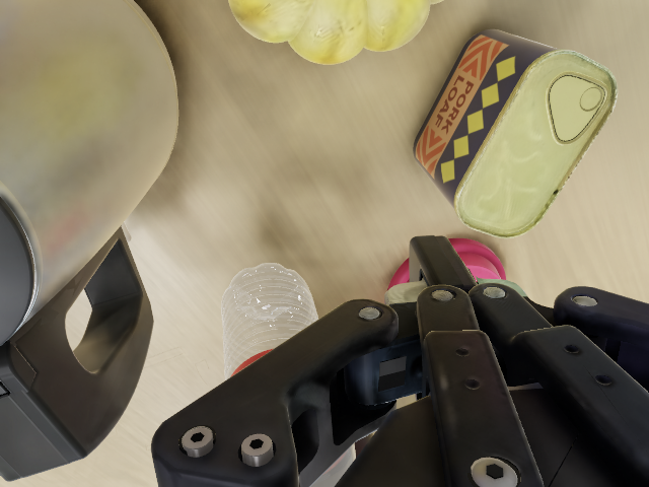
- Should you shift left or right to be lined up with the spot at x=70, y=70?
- left
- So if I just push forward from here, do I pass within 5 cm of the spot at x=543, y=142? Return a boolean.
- false
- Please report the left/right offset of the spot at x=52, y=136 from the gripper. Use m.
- 0.115 m left
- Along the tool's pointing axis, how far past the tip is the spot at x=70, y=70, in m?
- roughly 0.046 m
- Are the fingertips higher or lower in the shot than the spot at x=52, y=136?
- lower
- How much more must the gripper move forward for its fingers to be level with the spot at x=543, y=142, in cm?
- roughly 12.4 cm
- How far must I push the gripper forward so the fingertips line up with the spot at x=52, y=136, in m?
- roughly 0.015 m
